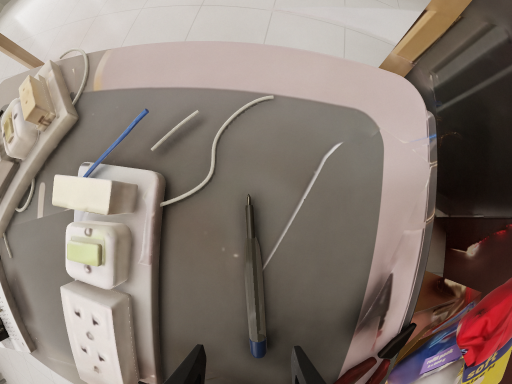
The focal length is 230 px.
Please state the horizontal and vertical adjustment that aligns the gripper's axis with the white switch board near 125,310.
left by 87 mm and down by 11 mm
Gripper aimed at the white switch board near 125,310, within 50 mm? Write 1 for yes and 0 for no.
0
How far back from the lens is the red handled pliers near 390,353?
about 144 mm
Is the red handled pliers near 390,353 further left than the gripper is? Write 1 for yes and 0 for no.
0
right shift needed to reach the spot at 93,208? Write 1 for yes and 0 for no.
0
